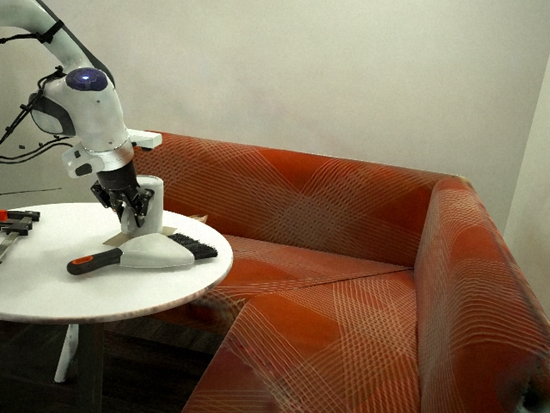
1. please estimate depth for the bar clamp near (21,226)
Approx. 116 cm
2. how far away is the white brush near (152,243) from the camera in this shot
Approx. 110 cm
3. Guess how far the surface at (326,250) is from the lens.
Approx. 205 cm
4. how far between the white brush near (152,243) and the bar clamp near (21,226)
Approx. 30 cm
5. I'm wondering how far the surface at (513,1) is from the surface at (326,250).
Approx. 112 cm
6. Between the surface at (205,152) and the surface at (358,275), what's the distance?
Approx. 73 cm
7. The surface at (401,89) to the surface at (51,224), how far?
Approx. 142 cm
